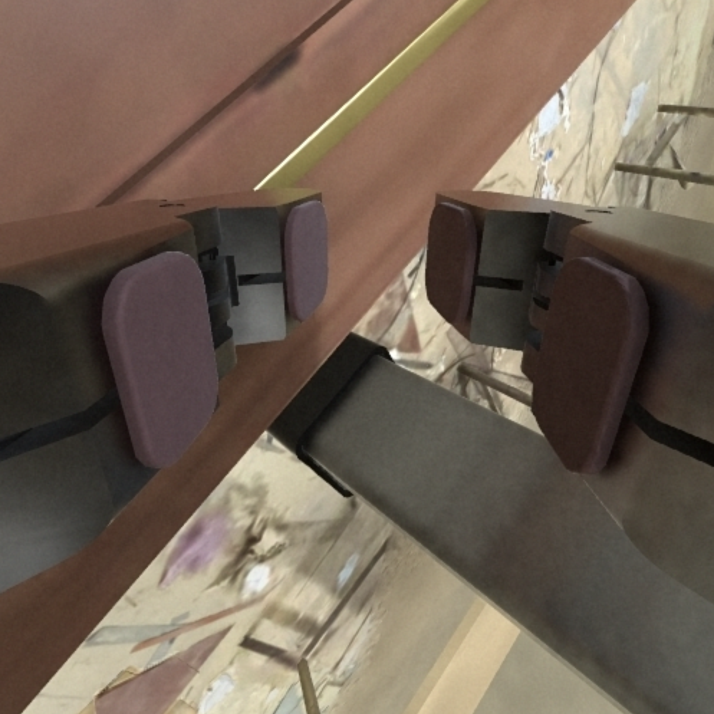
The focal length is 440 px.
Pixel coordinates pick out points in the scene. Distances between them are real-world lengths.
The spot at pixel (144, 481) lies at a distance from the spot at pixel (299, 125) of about 13.8 cm.
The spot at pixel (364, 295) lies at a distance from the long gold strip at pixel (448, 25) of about 11.9 cm.
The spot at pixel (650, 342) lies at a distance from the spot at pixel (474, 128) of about 20.9 cm.
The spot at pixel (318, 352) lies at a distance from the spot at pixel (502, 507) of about 20.1 cm.
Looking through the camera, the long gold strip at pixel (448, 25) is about 18.6 cm away.
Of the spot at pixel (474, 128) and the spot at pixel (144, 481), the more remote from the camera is the spot at pixel (474, 128).
